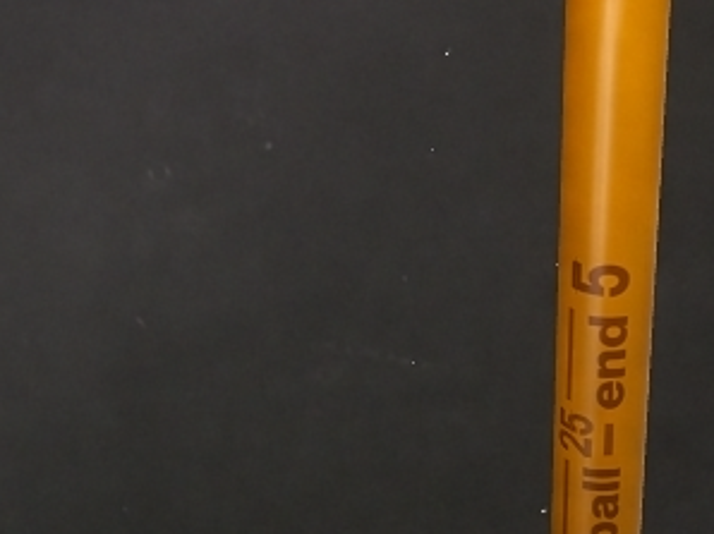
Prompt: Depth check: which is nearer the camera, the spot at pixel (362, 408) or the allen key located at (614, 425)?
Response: the allen key located at (614, 425)

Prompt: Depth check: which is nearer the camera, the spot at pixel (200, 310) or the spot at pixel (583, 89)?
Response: the spot at pixel (583, 89)

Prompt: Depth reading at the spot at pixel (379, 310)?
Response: ~0.319 m

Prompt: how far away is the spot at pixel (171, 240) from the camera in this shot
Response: ~0.315 m

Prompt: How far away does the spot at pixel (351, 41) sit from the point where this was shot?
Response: ~0.294 m

